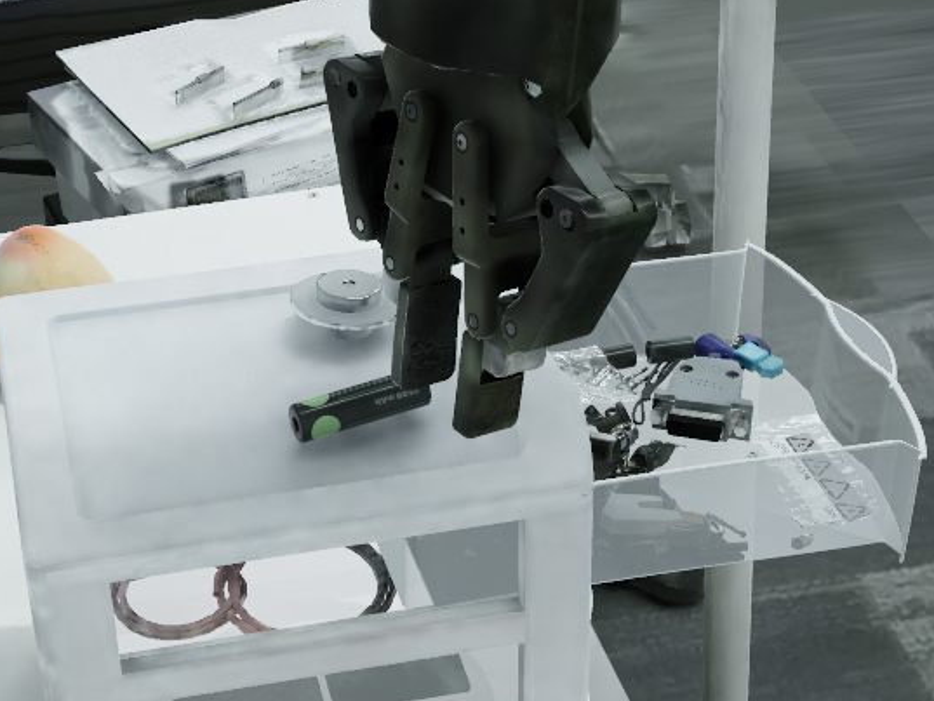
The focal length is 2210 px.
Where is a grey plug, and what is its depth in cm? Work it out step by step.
Position in the image: (717, 385)
Edge pixels: (654, 392), (752, 405)
Span in the image = sqrt((752 - 654)**2 + (405 - 392)**2) = 99 px
Physical span ~ 3.9 cm
Depth = focal length * physical span / span in the image = 2210 * 3.9 / 99 = 87.1 cm
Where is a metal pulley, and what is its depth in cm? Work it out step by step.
Position in the image: (359, 305)
Edge pixels: (343, 270), (343, 339)
Span in the image = 339 - 270 = 69 px
Physical span ~ 2.7 cm
Depth = focal length * physical span / span in the image = 2210 * 2.7 / 69 = 86.5 cm
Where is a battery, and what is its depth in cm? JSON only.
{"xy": [343, 413], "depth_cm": 76.7}
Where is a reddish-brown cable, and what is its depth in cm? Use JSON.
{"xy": [230, 607], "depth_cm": 86.4}
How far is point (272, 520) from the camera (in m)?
0.735
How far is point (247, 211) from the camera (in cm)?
127.7
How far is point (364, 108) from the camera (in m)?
0.697
